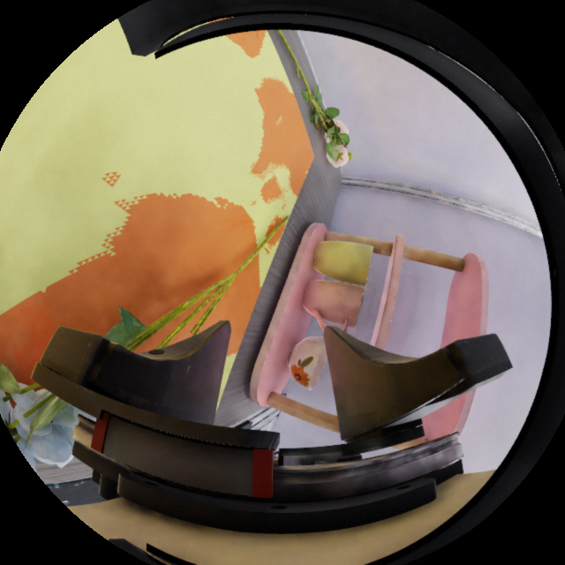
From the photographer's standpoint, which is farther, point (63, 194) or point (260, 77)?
point (260, 77)

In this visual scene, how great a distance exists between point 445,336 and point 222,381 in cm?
44.7

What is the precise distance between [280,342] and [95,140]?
35.9cm

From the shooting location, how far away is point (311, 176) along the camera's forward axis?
40.0cm

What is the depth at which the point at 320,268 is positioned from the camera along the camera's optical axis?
0.41 metres

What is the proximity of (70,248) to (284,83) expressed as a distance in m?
0.34

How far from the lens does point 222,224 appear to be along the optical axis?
0.702 feet

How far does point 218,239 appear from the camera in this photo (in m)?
0.21

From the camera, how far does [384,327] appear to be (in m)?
0.28

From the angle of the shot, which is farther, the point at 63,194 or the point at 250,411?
the point at 250,411

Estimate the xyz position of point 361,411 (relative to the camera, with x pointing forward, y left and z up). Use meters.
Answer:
(0.078, -0.035, -0.057)

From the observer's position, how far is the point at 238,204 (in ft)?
0.75

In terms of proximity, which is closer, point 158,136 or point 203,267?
point 158,136

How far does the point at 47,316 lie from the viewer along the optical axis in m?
0.07

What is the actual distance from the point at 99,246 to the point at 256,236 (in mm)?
195

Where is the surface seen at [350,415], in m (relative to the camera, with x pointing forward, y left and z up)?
(0.090, -0.034, -0.067)

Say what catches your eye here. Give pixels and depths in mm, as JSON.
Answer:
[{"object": "pink mug", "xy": [331, 301], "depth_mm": 379}, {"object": "pink tiered rack", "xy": [474, 298], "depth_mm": 262}, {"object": "bowl", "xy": [309, 370], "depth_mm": 365}, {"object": "yellow-green cup", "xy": [358, 258], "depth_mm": 369}, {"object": "rose stem", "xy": [334, 147], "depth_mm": 414}]

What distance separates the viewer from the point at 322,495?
0.84 inches
